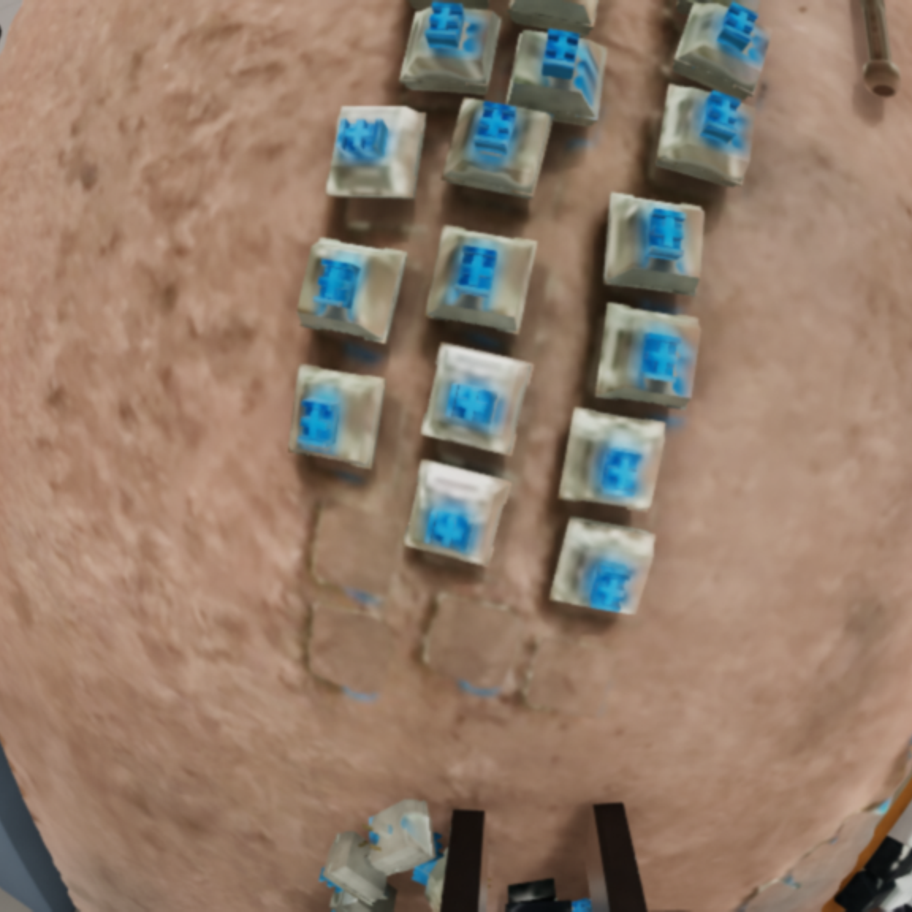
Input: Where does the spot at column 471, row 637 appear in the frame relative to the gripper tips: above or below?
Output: The spot at column 471, row 637 appears above the gripper tips in the frame.
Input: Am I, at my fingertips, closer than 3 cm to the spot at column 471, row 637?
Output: no
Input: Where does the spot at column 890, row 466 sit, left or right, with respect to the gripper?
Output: Right for the spot at column 890, row 466.
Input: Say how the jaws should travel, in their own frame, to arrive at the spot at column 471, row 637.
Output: You'd move 1.3 cm left, 4.9 cm up and 0.8 cm forward.
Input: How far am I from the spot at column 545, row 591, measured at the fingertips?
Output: It's 5.9 cm.
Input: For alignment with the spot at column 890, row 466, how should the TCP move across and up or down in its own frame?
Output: Move 6.9 cm right and 8.2 cm up.
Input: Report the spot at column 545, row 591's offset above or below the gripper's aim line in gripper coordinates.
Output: The up/down offset of the spot at column 545, row 591 from the tool axis, in the gripper frame, is 5.9 cm up.
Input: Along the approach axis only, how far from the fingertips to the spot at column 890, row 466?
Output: Something like 0.6 cm.
